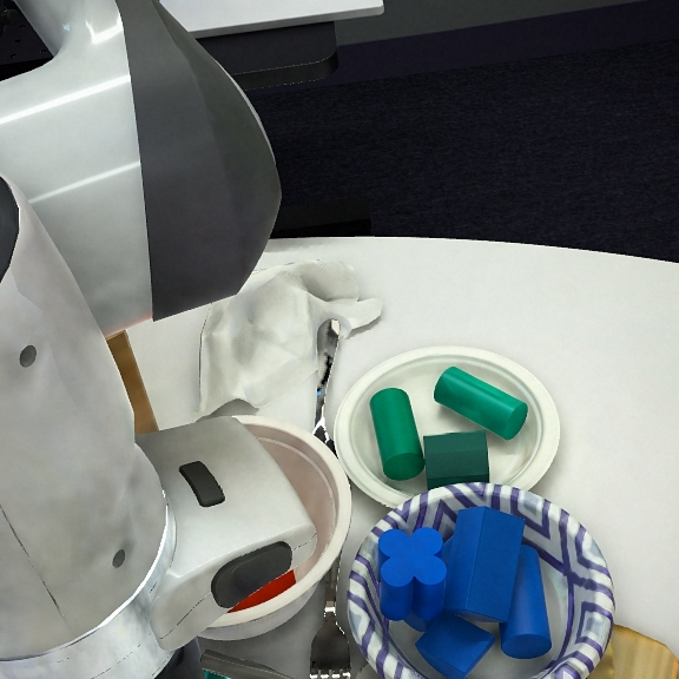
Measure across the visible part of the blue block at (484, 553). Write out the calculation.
True size ≈ 6.5 cm
Opposite edges: (473, 620), (492, 508)
Apparent size = sqrt((492 - 473)^2 + (620 - 508)^2) = 114 px
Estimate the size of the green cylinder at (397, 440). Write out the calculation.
True size ≈ 6.5 cm
Opposite edges: (384, 389), (407, 479)
Apparent size = sqrt((407 - 384)^2 + (479 - 389)^2) = 93 px
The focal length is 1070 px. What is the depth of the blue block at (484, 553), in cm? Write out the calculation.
Distance from the camera = focal length * true size / apparent size = 1070 * 6.5 / 114 = 61.0 cm
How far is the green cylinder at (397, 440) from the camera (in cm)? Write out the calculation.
Distance from the camera = focal length * true size / apparent size = 1070 * 6.5 / 93 = 74.8 cm
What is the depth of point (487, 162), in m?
2.23
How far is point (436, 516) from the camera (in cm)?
66.0
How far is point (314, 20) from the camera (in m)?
0.88
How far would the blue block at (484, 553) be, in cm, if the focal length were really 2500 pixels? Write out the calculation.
Distance from the camera = focal length * true size / apparent size = 2500 * 6.5 / 114 = 142.5 cm
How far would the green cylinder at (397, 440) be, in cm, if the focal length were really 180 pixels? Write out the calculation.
Distance from the camera = focal length * true size / apparent size = 180 * 6.5 / 93 = 12.6 cm
